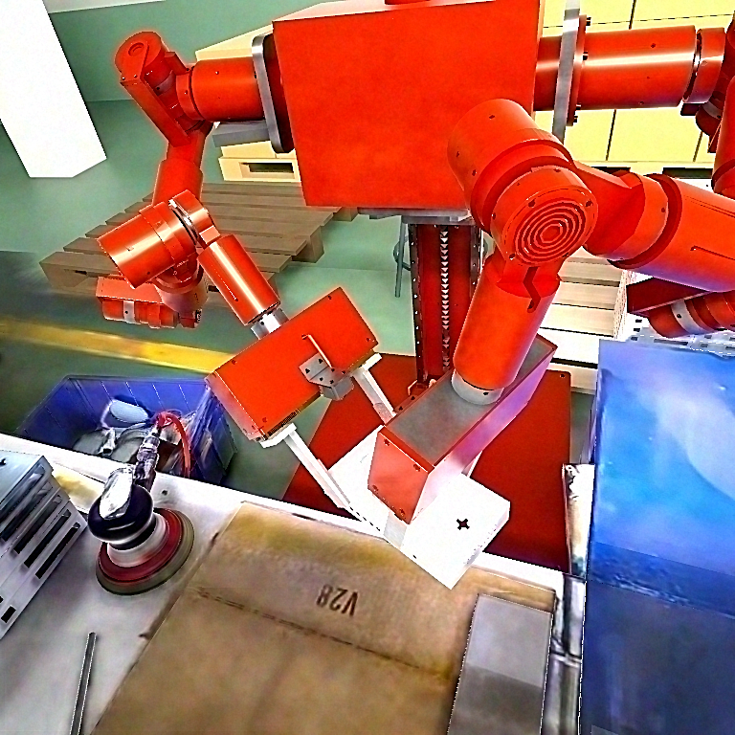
Measured from the camera, the grey metal block seen at (487, 695) is 0.48 m away.
When the point at (612, 538) and the point at (687, 647) are compared by camera distance, the farther is the point at (612, 538).
Between the point at (313, 384) and the point at (636, 438), the object deeper in the scene is the point at (636, 438).
The distance from the grey metal block seen at (487, 695) to the point at (636, 438) is 0.56 m.
The point at (321, 424) is at a depth of 1.26 m.
